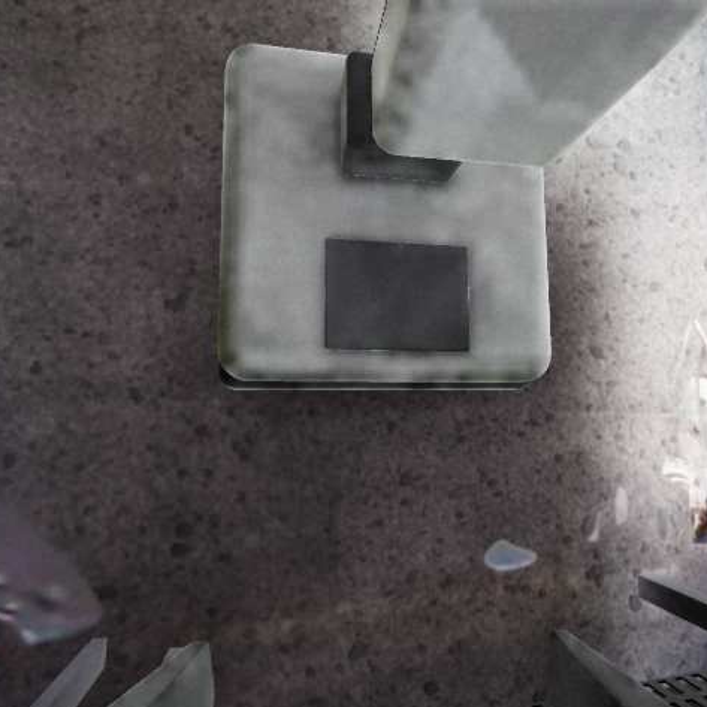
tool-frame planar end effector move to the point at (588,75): 13.5 cm right, then 17.7 cm up
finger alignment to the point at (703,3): 17.3 cm right, then 19.7 cm up
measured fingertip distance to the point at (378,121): 39.6 cm
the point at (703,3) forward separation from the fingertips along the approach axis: 22.9 cm
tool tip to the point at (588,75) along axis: 28.5 cm
